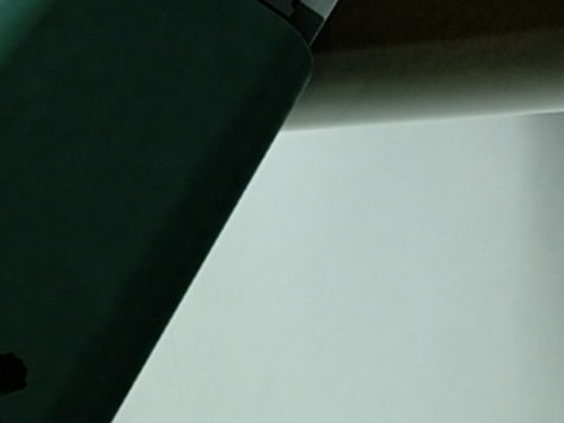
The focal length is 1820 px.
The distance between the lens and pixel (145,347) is 23.2 cm.
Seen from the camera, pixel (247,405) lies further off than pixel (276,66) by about 33.8 cm.
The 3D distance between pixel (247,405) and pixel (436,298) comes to 13.6 cm.
